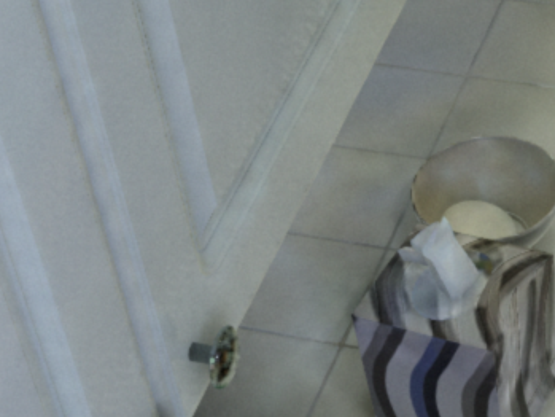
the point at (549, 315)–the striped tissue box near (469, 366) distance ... 10 cm
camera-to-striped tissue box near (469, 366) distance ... 164 cm
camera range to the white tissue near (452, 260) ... 164 cm
